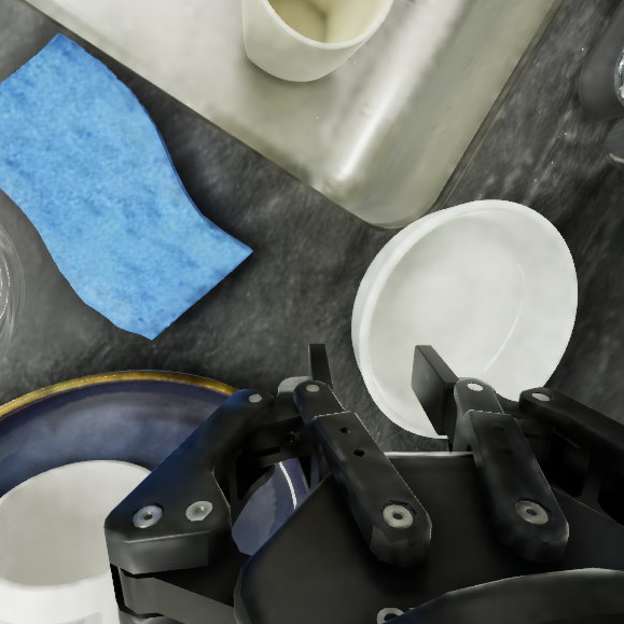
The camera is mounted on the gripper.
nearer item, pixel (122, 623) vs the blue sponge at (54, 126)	pixel (122, 623)
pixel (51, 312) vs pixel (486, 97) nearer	pixel (51, 312)
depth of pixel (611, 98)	9.2 inches
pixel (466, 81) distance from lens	11.3 inches
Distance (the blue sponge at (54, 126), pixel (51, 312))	3.7 inches
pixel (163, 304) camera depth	7.5 inches
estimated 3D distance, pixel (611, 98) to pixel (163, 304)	11.3 inches
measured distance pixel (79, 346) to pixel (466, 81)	12.5 inches
